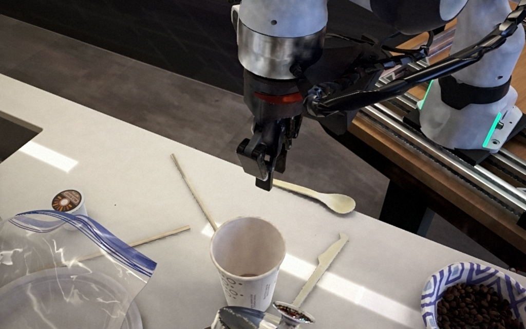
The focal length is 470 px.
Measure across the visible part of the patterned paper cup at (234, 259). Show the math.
True size ≈ 8.0 cm
Opposite edges: (210, 255), (279, 267)
Size in the image = sqrt((279 - 210)^2 + (267 - 255)^2) = 70 px
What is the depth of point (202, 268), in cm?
65.9
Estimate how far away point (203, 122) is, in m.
2.19
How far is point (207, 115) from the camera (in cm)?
222.9
